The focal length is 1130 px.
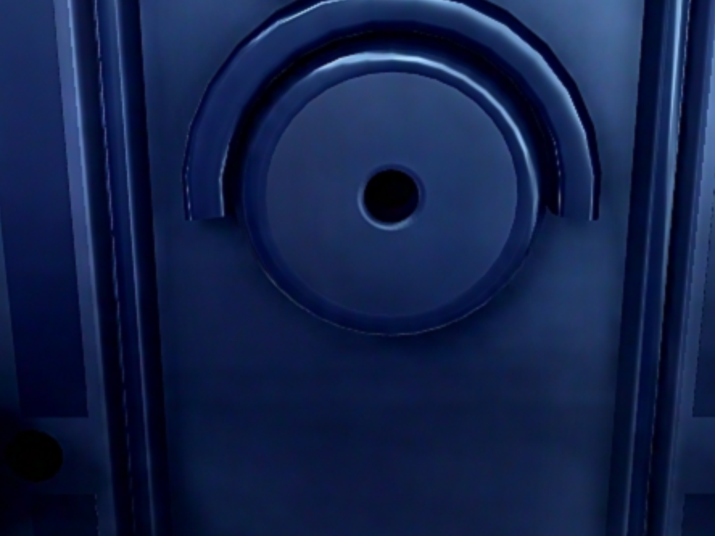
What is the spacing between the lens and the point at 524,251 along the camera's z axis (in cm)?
9.9

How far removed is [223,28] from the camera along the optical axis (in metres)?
0.10

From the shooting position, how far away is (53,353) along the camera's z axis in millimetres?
102

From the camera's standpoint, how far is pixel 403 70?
3.69 inches

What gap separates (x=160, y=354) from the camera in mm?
107

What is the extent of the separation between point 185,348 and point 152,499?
0.050 feet

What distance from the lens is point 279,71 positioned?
0.311 ft

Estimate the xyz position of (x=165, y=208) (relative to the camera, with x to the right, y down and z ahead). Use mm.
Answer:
(-17, -5, 102)

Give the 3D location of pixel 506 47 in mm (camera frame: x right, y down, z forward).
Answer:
(12, -18, 93)

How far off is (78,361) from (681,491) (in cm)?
5.7

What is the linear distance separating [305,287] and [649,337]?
0.104 ft

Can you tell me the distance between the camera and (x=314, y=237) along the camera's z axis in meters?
0.10

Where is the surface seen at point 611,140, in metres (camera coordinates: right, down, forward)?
(0.023, -0.011, 0.100)

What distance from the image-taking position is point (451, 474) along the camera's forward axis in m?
0.11

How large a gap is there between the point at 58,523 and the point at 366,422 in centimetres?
3.1

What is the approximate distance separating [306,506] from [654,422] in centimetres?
3.5

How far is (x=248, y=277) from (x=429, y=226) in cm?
1.8

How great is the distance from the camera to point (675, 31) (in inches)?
3.67
